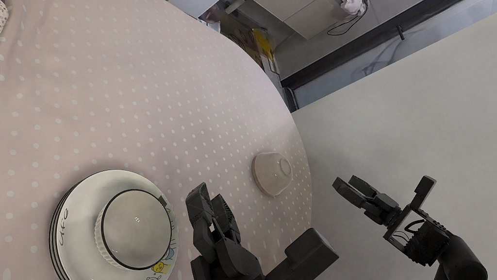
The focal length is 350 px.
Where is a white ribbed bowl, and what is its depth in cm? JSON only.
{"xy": [140, 218], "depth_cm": 57.6}
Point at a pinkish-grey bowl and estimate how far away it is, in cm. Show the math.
Position in the image: (275, 171)
Edge pixels: (264, 153), (282, 190)
Apparent size = sqrt((282 - 264)^2 + (190 - 153)^2) = 41 px
Actual size: about 11.4 cm
Distance from the camera = focal length * actual size / apparent size = 350 * 11.4 / 41 = 97.3 cm
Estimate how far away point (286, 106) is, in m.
1.264
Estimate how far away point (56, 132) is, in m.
0.564
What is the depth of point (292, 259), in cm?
36.2
